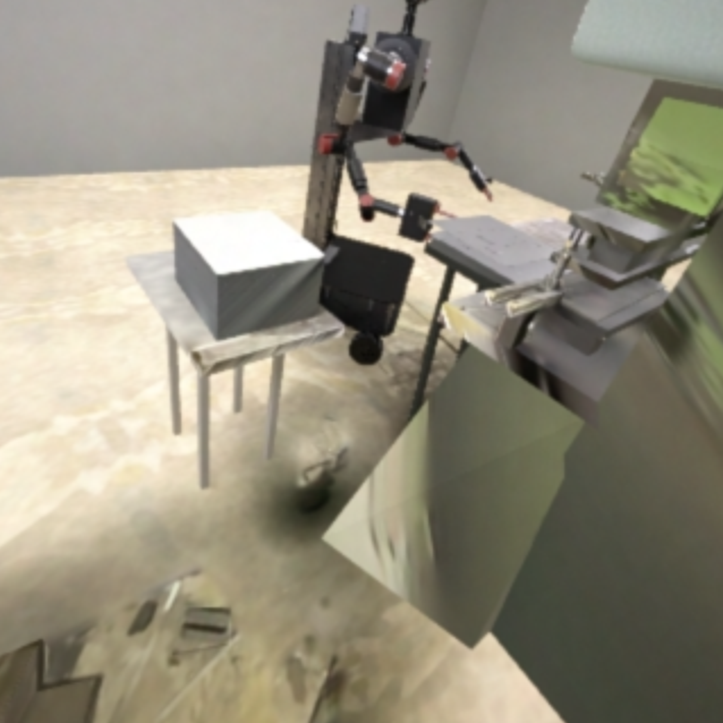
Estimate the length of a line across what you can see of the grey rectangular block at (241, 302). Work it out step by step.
True size ≈ 32.1 cm
Endpoints: (181, 288), (305, 318)
Size in pixels = √((305 - 181)² + (318 - 288)²) = 128 px
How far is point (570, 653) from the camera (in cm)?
92.9
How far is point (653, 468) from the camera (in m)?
0.709
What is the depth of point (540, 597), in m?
0.959
